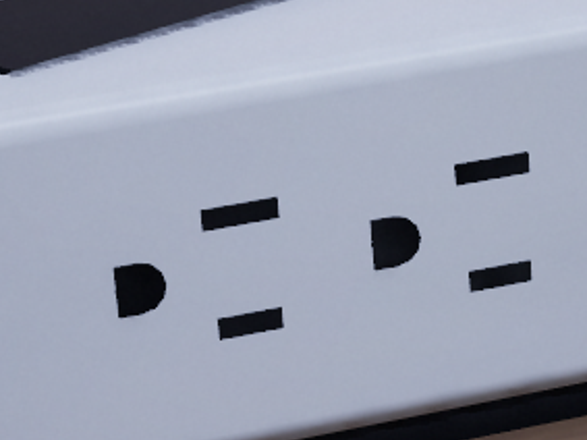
From the lens, the surface at 94,310 is about 390 millimetres away.
A straight line from the surface at 438,117 to the surface at 548,289 would be 25 millimetres long.
From the viewpoint of this photo, the surface at 305,119 is 392 millimetres away.
The distance between the camera and the surface at 220,189 comes out to 391 millimetres.
The actual distance between the surface at 137,169 and the surface at 455,111 is close to 37 millimetres.
